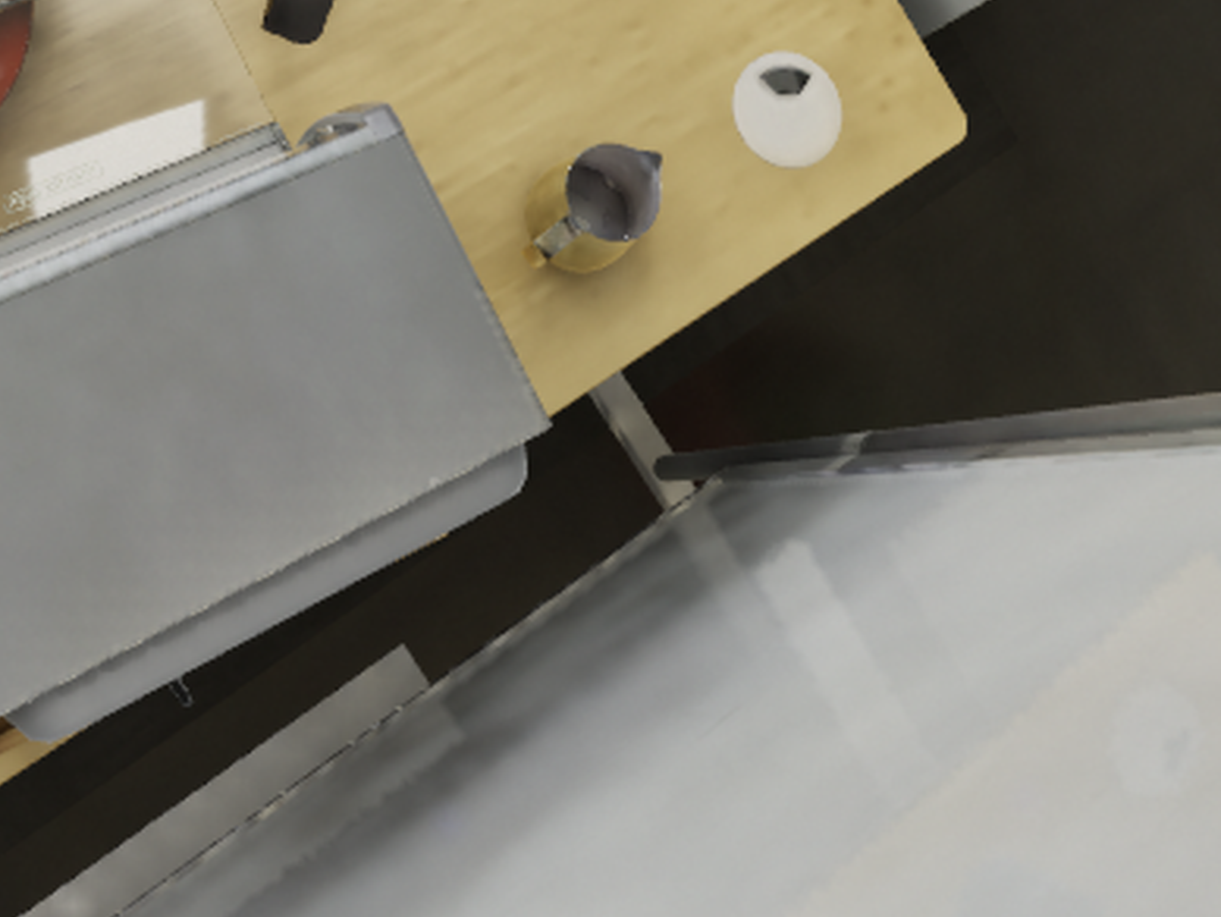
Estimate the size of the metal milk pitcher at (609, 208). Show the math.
Real size ≈ 9.3 cm
Endpoints: (527, 203), (658, 212)
Apparent size = √((658 − 527)² + (212 − 203)²) = 131 px
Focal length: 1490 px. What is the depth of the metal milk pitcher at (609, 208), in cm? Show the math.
Depth = focal length × real size ÷ apparent size = 1490 × 9.3 ÷ 131 = 105.8 cm
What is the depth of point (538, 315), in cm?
106.7
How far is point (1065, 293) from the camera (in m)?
2.10
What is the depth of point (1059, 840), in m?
0.60
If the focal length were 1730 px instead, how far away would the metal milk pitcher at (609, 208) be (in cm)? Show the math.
Depth = focal length × real size ÷ apparent size = 1730 × 9.3 ÷ 131 = 122.8 cm
